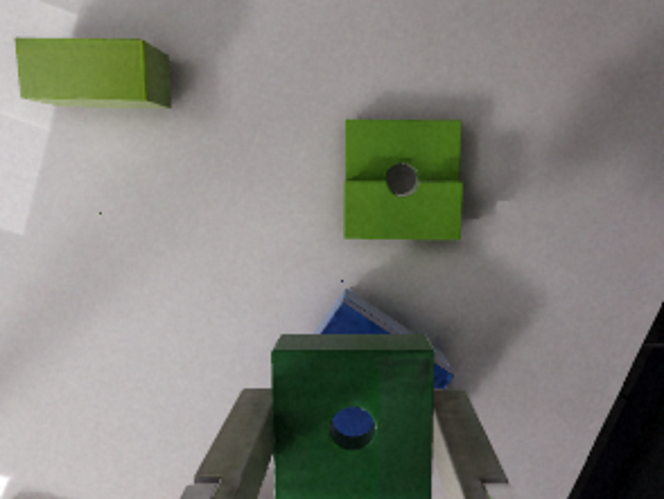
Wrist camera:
Query: Find the distance between the light green block at <367, 211> and the camera. (Unit: metres) Round it.
Result: 0.23
Query: Give me the range from the camera to point <601, 1>. (Unit: metres) Round it.
Result: 0.23
Query: How much distance separates the camera from point <190, 260>? (Unit: metres) Round it.
Result: 0.27
Query: Find the depth of the dark green square block at <405, 452>. (Unit: metres) Round it.
Result: 0.17
Query: Is point <527, 466> in front of point <504, 39>, as seen from the camera? Write 1 for yes and 0 for no.
Result: 0
Query: As seen in the photo, which lies farther from the camera: point <326, 342> or point <495, 330>?
Result: point <495, 330>
